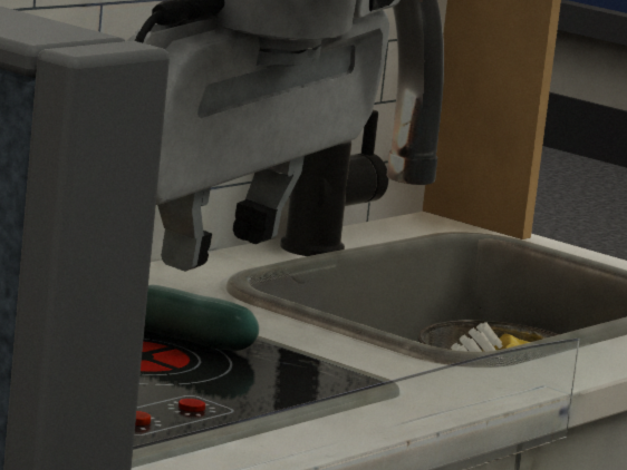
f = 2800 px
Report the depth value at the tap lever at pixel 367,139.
~1.6 m
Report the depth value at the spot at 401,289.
~1.6 m
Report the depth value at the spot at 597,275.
~1.6 m
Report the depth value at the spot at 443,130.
~1.7 m
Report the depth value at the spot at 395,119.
~1.5 m
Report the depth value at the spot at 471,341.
~1.6 m
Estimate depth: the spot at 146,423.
~1.2 m
